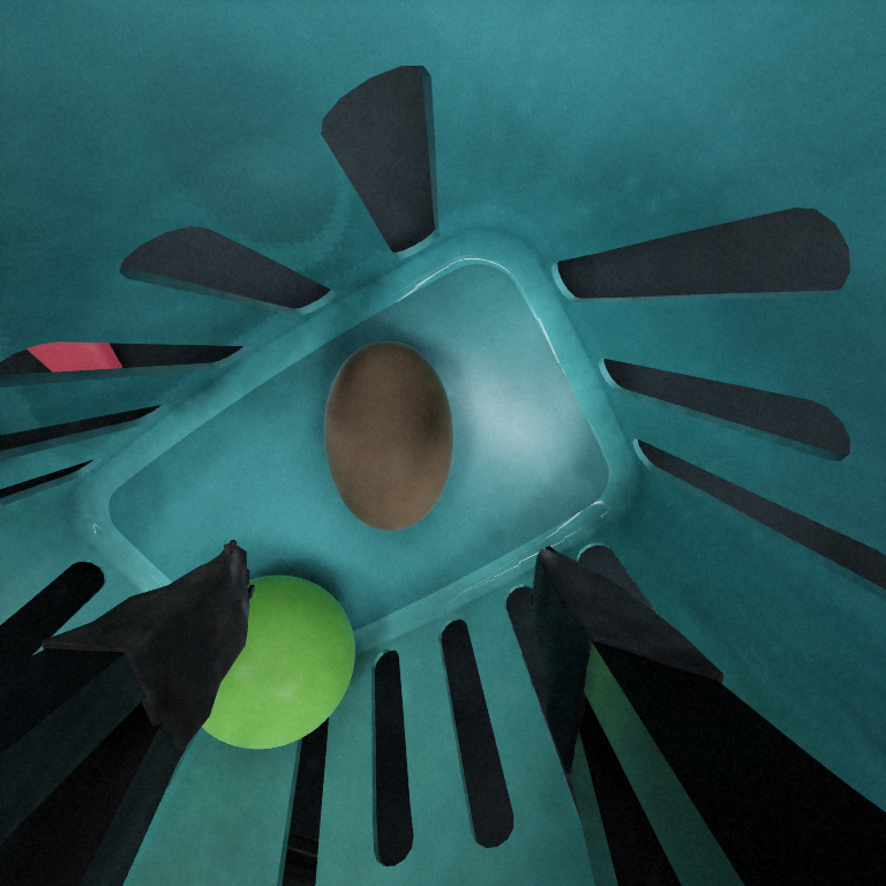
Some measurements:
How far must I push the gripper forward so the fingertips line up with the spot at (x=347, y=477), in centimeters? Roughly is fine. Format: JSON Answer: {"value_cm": 4}
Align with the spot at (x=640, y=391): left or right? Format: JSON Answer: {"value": "right"}
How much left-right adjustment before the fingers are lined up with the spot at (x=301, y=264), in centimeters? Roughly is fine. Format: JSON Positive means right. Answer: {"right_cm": -2}
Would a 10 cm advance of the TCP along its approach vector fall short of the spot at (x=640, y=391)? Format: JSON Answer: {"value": false}
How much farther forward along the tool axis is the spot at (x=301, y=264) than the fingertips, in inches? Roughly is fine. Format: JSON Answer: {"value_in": 1}
